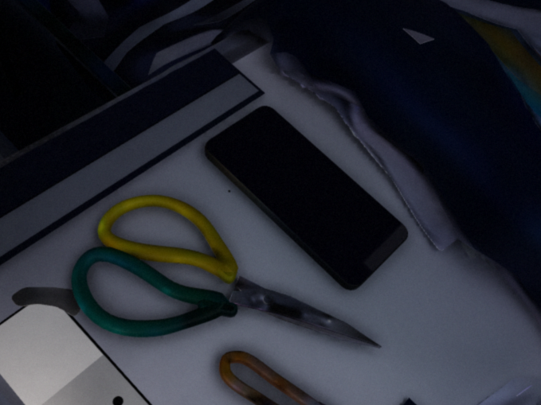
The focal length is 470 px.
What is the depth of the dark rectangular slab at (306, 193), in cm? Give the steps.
Actual size: about 16.0 cm
Endpoints: (233, 123), (381, 264)
Size in pixels = sqrt((381 - 233)^2 + (264 - 123)^2) = 204 px
Distance from the camera = focal length * actual size / size in pixels = 470 * 16.0 / 204 = 36.9 cm
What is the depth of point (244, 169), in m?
0.356
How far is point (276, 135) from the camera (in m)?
0.376
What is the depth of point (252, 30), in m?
0.426
